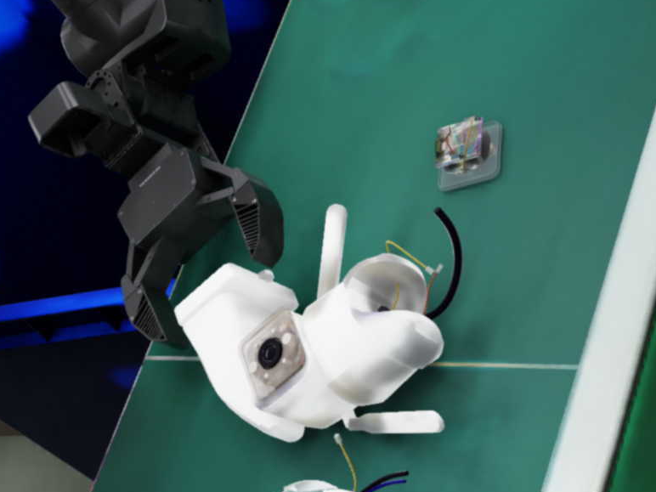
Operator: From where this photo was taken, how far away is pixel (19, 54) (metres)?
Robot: 2.17 m
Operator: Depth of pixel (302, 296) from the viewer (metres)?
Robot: 1.57 m
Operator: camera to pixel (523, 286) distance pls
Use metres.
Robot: 1.46 m
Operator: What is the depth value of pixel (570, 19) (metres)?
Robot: 1.59 m
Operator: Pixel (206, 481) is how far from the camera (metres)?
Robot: 1.51 m
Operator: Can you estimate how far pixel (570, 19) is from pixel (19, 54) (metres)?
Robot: 0.78 m
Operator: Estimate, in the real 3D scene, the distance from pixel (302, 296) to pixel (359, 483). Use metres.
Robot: 0.19 m
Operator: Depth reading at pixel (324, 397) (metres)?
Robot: 1.43 m
